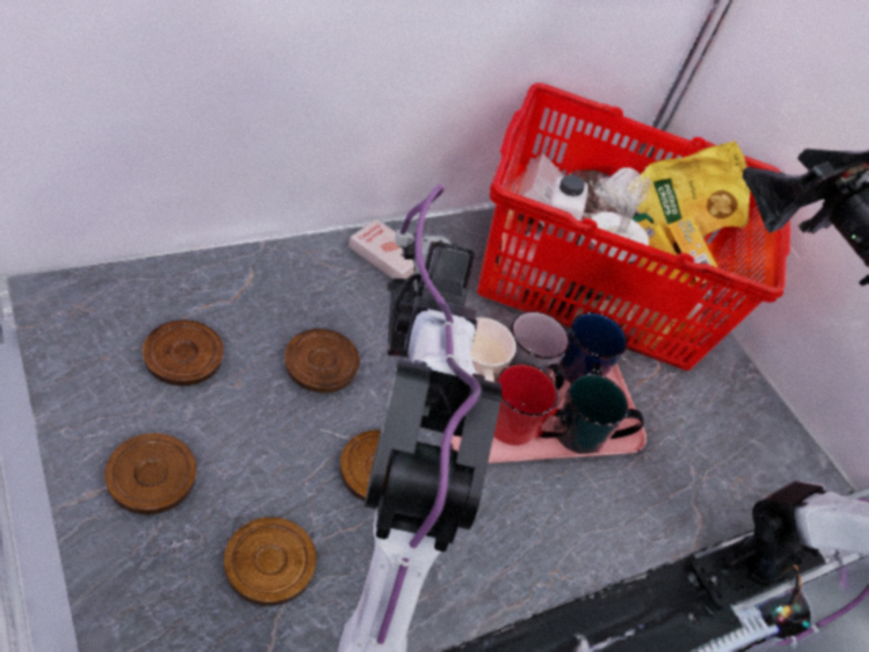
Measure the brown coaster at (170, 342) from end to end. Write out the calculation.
Actual span: about 10.9 cm
Endpoints: (142, 352), (224, 352)
Span in pixels = 224 - 142 = 82 px
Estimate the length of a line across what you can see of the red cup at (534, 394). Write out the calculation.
Actual span: about 10.4 cm
Endpoints: (533, 440), (535, 367)
Span in pixels = sqrt((535 - 533)^2 + (440 - 367)^2) = 73 px
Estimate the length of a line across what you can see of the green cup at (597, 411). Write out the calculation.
Actual span: about 11.6 cm
Endpoints: (561, 443), (622, 391)
Span in pixels = sqrt((622 - 561)^2 + (443 - 391)^2) = 80 px
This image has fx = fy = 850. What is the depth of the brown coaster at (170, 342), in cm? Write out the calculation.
Distance from the camera = focal length * actual span / span in pixels = 850 * 10.9 / 82 = 113.0 cm
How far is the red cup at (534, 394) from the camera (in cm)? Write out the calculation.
Distance from the camera = focal length * actual span / span in pixels = 850 * 10.4 / 73 = 121.1 cm
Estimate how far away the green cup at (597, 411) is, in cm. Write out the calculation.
Distance from the camera = focal length * actual span / span in pixels = 850 * 11.6 / 80 = 123.2 cm
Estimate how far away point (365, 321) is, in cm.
131.9
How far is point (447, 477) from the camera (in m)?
0.673
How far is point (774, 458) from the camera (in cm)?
132.0
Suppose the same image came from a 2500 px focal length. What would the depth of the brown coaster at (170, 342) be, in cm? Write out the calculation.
Distance from the camera = focal length * actual span / span in pixels = 2500 * 10.9 / 82 = 332.3 cm
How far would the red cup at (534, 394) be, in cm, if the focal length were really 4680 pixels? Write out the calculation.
Distance from the camera = focal length * actual span / span in pixels = 4680 * 10.4 / 73 = 666.7 cm
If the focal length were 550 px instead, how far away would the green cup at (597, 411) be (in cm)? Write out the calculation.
Distance from the camera = focal length * actual span / span in pixels = 550 * 11.6 / 80 = 79.8 cm
